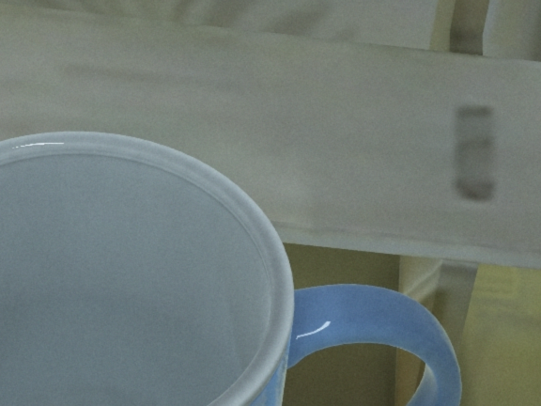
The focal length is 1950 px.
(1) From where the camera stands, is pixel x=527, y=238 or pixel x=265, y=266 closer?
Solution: Pixel x=265, y=266
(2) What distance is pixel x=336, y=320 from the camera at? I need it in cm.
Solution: 37.6 cm
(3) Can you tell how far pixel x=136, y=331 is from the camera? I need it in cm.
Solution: 42.0 cm
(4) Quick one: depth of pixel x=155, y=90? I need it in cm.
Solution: 45.0 cm
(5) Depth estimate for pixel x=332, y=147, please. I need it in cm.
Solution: 44.2 cm
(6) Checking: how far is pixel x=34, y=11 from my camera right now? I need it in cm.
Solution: 46.5 cm
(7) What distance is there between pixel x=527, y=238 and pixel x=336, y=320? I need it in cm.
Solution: 6.9 cm
